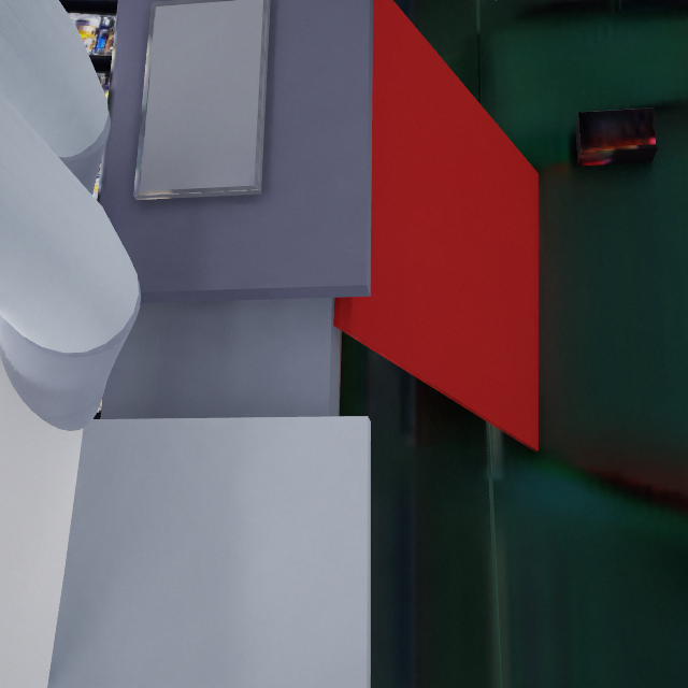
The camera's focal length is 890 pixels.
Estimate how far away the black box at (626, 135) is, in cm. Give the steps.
Actual size ≈ 9.7 cm
Opposite edges: (576, 139), (656, 134)
Apparent size = √((656 − 576)² + (139 − 134)²) = 80 px
Depth = focal length × actual size / apparent size = 890 × 9.7 / 80 = 107.9 cm
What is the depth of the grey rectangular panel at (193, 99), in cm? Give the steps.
Actual size ≈ 9.9 cm
Opposite edges: (143, 97), (265, 102)
Apparent size = √((265 − 143)² + (102 − 97)²) = 122 px
Depth = focal length × actual size / apparent size = 890 × 9.9 / 122 = 72.2 cm
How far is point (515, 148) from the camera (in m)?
1.095
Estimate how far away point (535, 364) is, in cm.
108.4
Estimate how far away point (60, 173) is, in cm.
36.9
